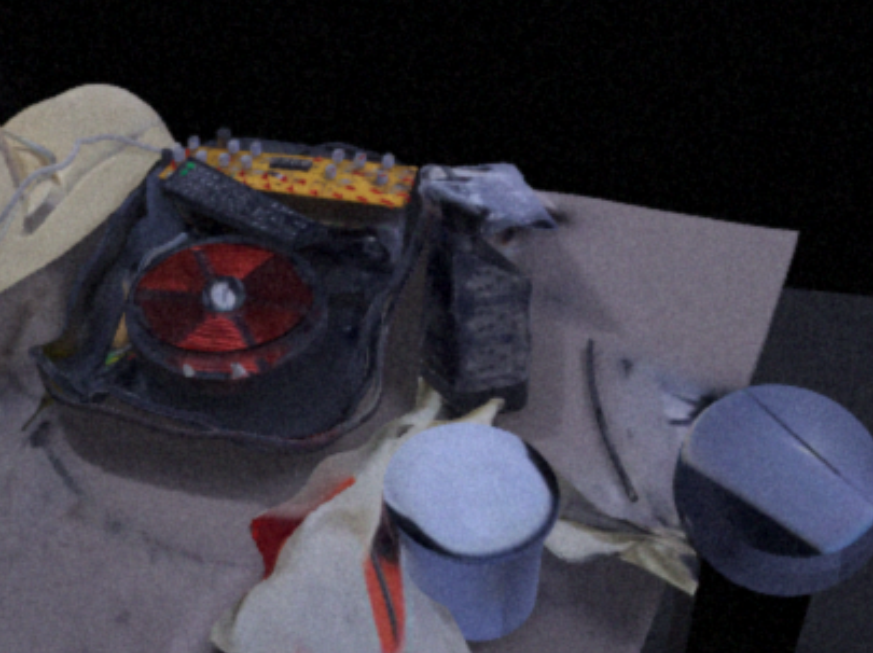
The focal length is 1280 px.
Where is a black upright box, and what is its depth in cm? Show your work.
Position in the image: (464, 324)
Edges: (422, 311), (532, 321)
Apparent size = sqrt((532 - 422)^2 + (321 - 311)^2) = 110 px
True size: about 10.8 cm
Depth = focal length * true size / apparent size = 1280 * 10.8 / 110 = 125.7 cm
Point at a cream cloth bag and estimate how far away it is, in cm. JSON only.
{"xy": [343, 544], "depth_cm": 108.0}
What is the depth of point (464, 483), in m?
0.975
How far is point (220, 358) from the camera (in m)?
1.217
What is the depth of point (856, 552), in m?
1.016
